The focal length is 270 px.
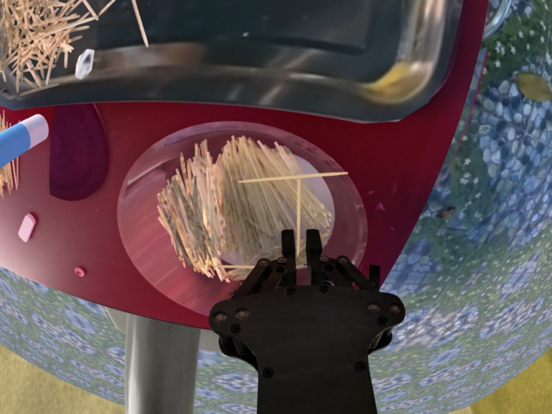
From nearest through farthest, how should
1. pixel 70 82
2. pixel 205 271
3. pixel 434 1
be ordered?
pixel 434 1
pixel 70 82
pixel 205 271

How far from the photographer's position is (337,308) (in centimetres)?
11.2

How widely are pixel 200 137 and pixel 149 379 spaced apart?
521 mm

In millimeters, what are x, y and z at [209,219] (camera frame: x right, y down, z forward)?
(-41, 8, 160)

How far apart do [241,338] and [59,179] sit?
0.588 feet

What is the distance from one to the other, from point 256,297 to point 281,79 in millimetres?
108

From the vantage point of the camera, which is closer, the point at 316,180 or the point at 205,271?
the point at 316,180

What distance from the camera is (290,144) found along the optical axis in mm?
137

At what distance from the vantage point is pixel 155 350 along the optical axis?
17.23 inches

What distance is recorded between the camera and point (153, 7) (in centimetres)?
10.3

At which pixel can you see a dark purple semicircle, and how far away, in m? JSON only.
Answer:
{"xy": [82, 155], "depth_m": 0.148}

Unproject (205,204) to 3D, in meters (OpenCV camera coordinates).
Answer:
(-0.042, -0.001, 0.154)

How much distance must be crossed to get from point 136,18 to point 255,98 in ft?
0.274

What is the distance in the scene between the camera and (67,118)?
13.3 centimetres

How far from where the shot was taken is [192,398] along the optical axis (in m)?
0.467

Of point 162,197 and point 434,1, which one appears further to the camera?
point 162,197

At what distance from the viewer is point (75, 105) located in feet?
0.422

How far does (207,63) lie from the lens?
0.401 feet
